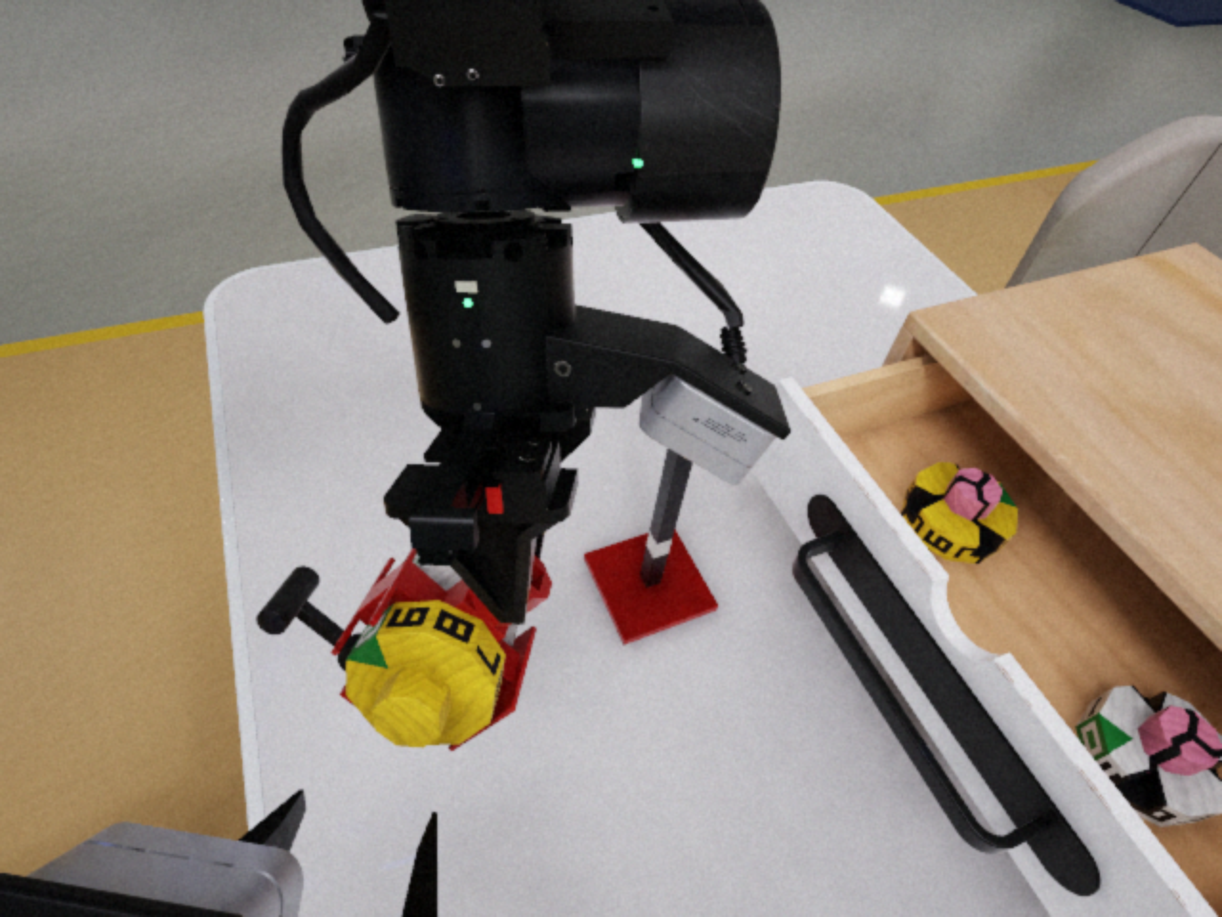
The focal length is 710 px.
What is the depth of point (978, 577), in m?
0.417
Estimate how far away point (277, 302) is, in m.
0.705
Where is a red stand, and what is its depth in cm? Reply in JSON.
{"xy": [638, 598], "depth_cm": 52.0}
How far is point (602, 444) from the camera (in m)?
0.623
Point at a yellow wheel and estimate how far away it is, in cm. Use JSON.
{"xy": [421, 673], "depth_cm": 27.9}
